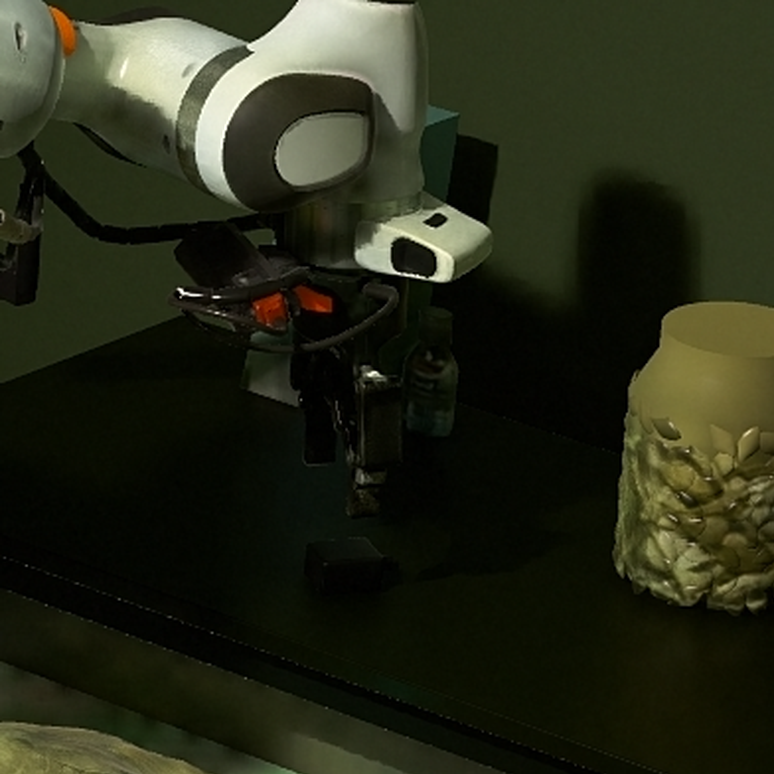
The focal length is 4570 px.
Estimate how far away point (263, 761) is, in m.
3.069
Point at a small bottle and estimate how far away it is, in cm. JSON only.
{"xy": [435, 338], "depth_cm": 324.2}
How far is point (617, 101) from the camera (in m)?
3.214
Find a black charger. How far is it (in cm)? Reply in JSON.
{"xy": [356, 553], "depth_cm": 299.4}
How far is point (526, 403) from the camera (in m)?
3.339
